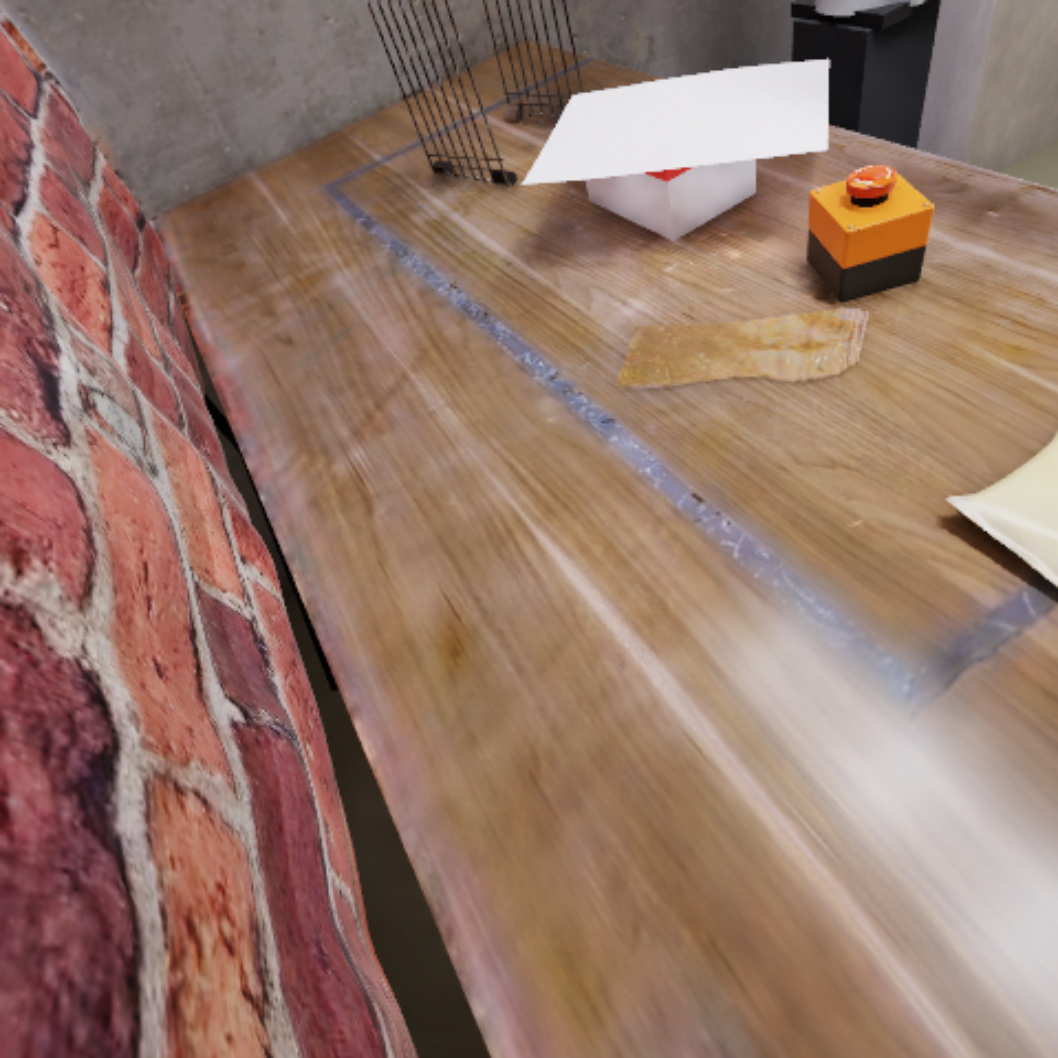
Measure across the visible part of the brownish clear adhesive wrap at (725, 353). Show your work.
Actual size ≈ 19.1 cm
Opposite edges: (624, 363), (861, 340)
Size in the image = √((861 − 624)² + (363 − 340)²) = 238 px
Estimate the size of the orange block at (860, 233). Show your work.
Actual size ≈ 9.6 cm
Opposite edges: (808, 233), (930, 233)
Size in the image = 930 − 808 = 122 px
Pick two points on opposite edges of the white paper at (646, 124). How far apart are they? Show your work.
Actual size ≈ 27.8 cm
Opposite edges: (548, 137), (828, 103)
Size in the image = √((828 − 548)² + (137 − 103)²) = 282 px
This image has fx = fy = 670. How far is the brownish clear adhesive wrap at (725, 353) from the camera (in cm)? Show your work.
Distance from the camera = focal length × actual size ÷ size in the image = 670 × 19.1 ÷ 238 = 53.8 cm
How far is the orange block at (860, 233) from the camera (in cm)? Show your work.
Distance from the camera = focal length × actual size ÷ size in the image = 670 × 9.6 ÷ 122 = 52.7 cm
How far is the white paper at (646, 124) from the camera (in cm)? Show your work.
Distance from the camera = focal length × actual size ÷ size in the image = 670 × 27.8 ÷ 282 = 66.0 cm
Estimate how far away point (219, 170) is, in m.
1.11
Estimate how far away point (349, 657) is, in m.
0.46
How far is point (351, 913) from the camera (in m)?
0.34
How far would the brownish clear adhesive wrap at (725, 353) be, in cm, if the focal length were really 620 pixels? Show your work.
Distance from the camera = focal length × actual size ÷ size in the image = 620 × 19.1 ÷ 238 = 49.8 cm
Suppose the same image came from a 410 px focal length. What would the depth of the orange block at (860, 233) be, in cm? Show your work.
Distance from the camera = focal length × actual size ÷ size in the image = 410 × 9.6 ÷ 122 = 32.3 cm
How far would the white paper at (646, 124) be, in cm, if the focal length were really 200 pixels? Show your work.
Distance from the camera = focal length × actual size ÷ size in the image = 200 × 27.8 ÷ 282 = 19.7 cm
